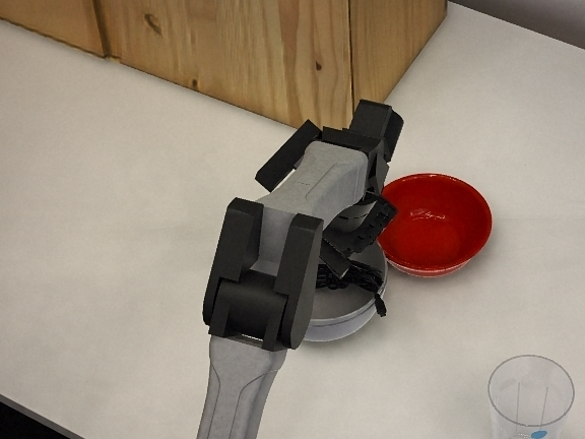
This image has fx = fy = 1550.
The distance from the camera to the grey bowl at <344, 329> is 1.89 m.
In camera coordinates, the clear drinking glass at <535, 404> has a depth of 1.78 m.
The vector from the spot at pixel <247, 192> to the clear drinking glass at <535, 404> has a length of 0.53 m.
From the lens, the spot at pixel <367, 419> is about 1.86 m away.
